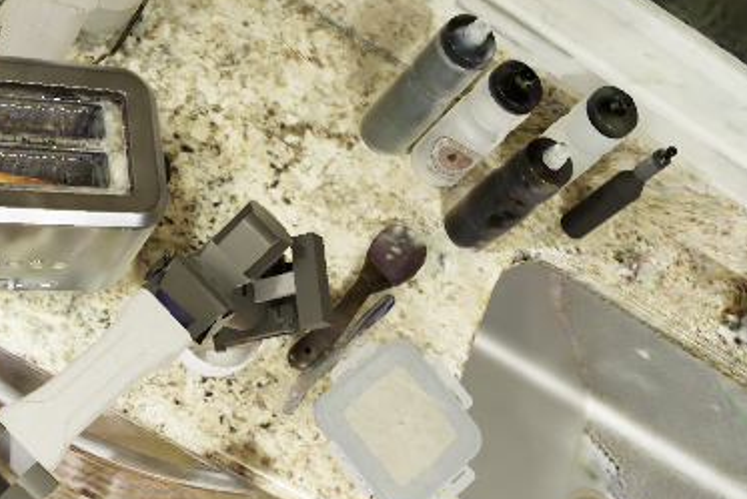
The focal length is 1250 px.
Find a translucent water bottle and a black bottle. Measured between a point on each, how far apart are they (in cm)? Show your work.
Translucent water bottle: pixel (455, 153), depth ~ 157.4 cm
Black bottle: pixel (483, 209), depth ~ 155.5 cm
Difference across the image ~ 7.9 cm
Depth difference = 157.4 - 155.5 = 1.9 cm
Distance = sqrt(difference across the image**2 + depth difference**2) = sqrt(7.9**2 + 1.9**2) = 8.1 cm
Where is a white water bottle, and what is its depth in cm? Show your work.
Pixel: (613, 123)
Opposite edges: (570, 110), (606, 154)
Size in the image = sqrt((606 - 570)**2 + (154 - 110)**2) = 57 px
Real size ~ 7.1 cm
Depth = focal length * real size / size in the image = 1250 * 7.1 / 57 = 155.7 cm
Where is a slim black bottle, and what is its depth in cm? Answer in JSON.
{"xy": [615, 195], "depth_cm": 161.7}
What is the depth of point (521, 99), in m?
1.473
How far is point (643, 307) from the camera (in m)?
1.729
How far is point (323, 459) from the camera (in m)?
1.456
